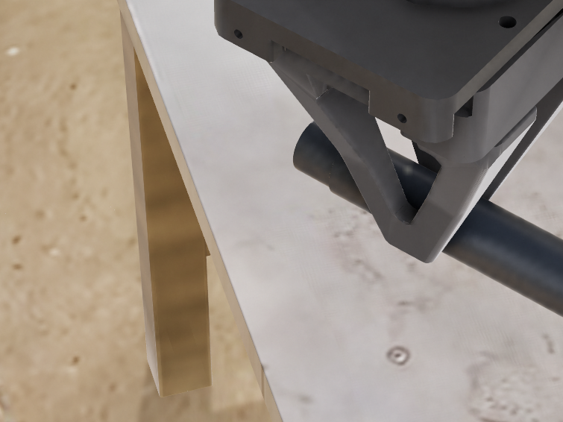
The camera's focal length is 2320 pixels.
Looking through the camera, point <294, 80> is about 55.6 cm away.
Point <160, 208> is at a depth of 154.9 cm.
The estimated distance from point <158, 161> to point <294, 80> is 96.5 cm.
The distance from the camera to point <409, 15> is 51.2 cm.
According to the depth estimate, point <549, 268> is 57.8 cm from the camera.
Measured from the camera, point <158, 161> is 151.7 cm away.
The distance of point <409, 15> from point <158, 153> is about 100.6 cm.
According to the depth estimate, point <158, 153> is 151.1 cm from the camera.
